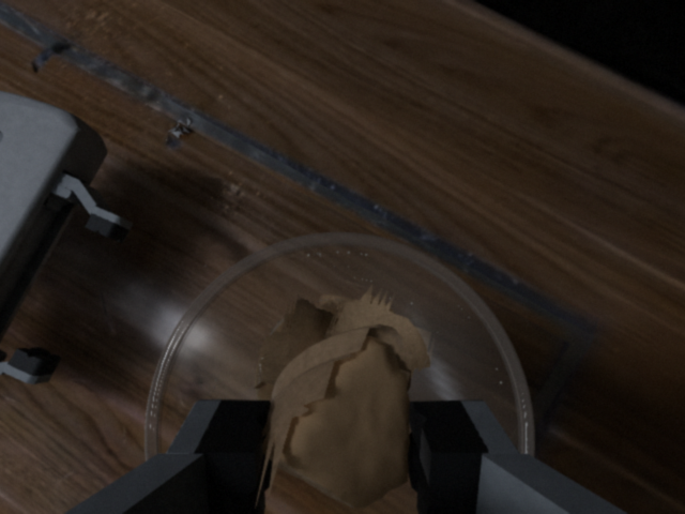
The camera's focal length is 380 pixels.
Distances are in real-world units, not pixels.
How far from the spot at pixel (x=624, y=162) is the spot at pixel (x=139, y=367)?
approx 49.2 centimeters
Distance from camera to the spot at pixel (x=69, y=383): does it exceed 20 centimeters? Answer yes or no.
yes
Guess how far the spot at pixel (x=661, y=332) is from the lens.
Its depth is about 34.8 centimeters.
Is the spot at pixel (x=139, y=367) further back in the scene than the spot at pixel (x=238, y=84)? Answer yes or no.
no
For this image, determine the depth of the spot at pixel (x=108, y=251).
Somewhere near 34.5 centimeters.
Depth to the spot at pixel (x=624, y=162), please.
Close to 37.8 centimeters.
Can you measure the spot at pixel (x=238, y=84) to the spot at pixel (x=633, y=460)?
I get 49.5 centimeters.
